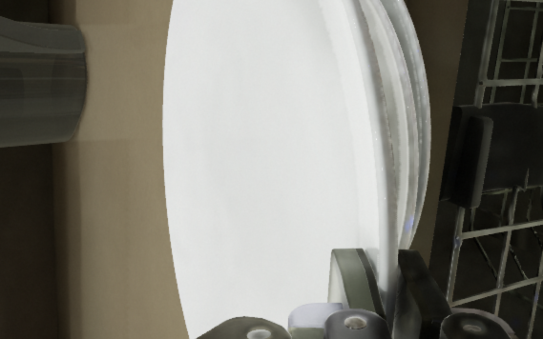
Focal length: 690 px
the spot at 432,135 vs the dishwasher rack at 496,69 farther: the dishwasher rack at 496,69
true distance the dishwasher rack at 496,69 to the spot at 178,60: 668 mm
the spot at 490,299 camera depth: 905 mm
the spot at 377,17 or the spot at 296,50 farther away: the spot at 377,17
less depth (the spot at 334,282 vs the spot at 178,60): the spot at 334,282
